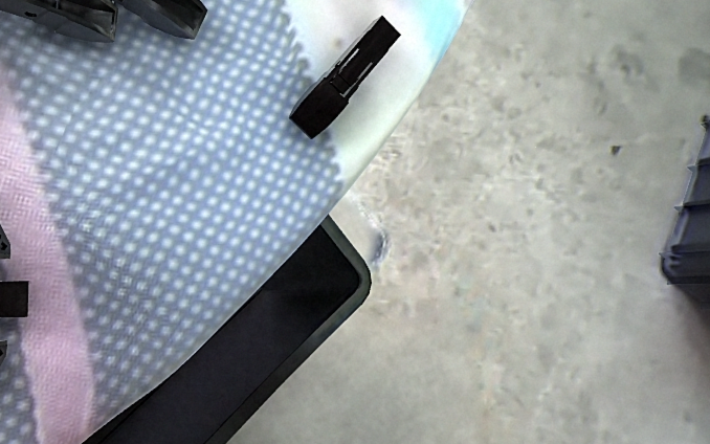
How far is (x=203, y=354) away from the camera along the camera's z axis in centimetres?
98.1

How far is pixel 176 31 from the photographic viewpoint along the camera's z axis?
0.771 feet

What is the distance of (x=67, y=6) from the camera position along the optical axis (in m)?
0.221

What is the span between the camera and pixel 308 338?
76.4 centimetres

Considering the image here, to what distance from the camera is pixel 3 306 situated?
0.194 m
